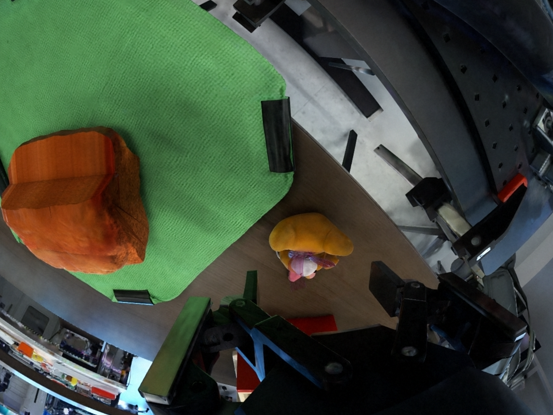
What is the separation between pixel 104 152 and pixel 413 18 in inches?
7.76

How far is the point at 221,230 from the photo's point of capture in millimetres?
196

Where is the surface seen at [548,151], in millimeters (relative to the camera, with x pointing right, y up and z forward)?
(261, 54, 139)

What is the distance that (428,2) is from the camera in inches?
3.79

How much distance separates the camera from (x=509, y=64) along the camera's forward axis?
0.370 ft

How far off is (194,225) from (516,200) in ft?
0.966

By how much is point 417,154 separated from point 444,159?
0.933m

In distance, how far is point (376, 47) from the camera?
0.125 m

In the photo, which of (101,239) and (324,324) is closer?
(101,239)

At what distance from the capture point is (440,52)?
11.4 centimetres

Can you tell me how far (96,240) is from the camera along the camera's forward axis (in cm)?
11.7

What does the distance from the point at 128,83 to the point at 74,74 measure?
1.79 inches

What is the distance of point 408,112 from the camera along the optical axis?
6.05 inches

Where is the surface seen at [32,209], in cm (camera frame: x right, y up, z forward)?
(-13.9, -0.1, 9.8)

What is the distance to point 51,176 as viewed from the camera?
116mm

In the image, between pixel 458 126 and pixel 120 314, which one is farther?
pixel 120 314

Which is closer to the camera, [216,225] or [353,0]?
[353,0]
